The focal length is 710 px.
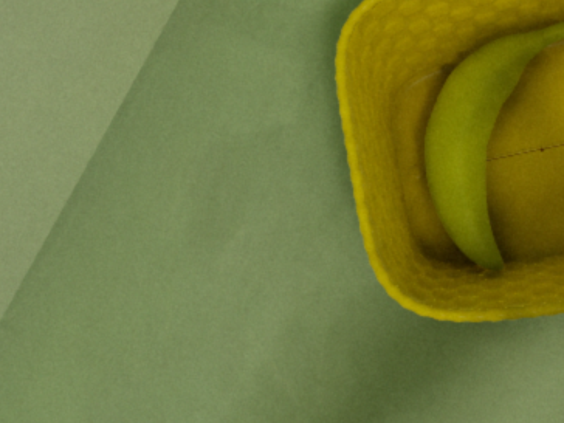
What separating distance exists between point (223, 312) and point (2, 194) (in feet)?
0.543

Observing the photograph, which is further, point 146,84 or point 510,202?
point 146,84

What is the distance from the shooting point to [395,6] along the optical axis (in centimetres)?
38.5

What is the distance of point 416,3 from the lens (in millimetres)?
387

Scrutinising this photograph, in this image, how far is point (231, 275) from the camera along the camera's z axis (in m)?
0.491

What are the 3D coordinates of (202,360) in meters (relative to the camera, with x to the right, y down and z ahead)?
(-0.055, 0.102, 0.493)

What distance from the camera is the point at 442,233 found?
0.454 metres

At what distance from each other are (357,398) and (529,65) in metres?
0.239

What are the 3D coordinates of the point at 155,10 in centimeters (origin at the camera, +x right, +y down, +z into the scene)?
(-8.9, -14.2, 49.3)

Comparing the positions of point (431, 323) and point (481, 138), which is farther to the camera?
point (431, 323)

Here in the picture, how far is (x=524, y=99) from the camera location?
0.446 m

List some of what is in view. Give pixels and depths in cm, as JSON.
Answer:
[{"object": "banana", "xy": [474, 85], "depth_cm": 41.5}]

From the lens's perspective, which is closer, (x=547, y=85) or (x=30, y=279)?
(x=547, y=85)

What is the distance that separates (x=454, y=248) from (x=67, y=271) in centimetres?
27.8

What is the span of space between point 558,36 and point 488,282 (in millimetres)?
149

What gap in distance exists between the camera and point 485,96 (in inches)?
16.39

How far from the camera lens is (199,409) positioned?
0.491m

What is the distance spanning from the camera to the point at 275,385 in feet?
1.571
